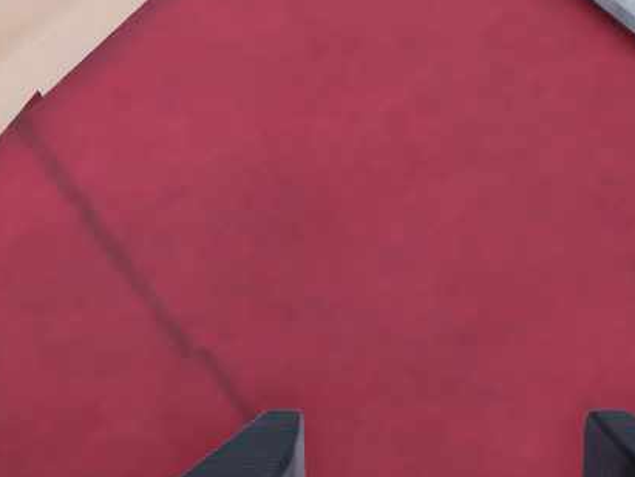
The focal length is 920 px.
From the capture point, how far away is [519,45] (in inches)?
6.29

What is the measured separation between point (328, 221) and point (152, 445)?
0.04 metres

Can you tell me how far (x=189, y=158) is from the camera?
0.15 m

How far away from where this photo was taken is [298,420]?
3.94 inches

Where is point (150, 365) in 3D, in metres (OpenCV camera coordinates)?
(-0.025, 0.019, 0.139)

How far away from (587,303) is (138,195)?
75 mm

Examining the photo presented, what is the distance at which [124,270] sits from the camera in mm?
142

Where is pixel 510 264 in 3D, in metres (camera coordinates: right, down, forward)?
(0.032, 0.004, 0.150)

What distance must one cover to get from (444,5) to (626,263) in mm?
54

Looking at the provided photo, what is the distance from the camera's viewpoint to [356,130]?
15.2cm

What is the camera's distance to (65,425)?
136 mm

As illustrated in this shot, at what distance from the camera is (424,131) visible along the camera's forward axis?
154mm

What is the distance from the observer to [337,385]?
0.467 feet

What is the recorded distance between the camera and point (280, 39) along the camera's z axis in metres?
0.15

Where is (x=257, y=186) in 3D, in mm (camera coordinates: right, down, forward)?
(-10, -9, 148)
